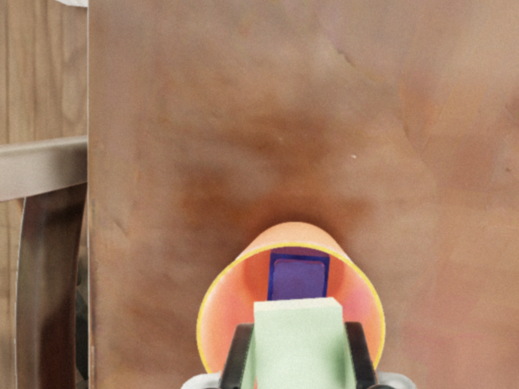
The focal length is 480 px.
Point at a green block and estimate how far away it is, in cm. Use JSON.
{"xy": [292, 337], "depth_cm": 16.9}
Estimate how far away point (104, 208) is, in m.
0.270
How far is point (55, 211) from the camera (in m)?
0.312
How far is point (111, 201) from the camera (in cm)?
26.9
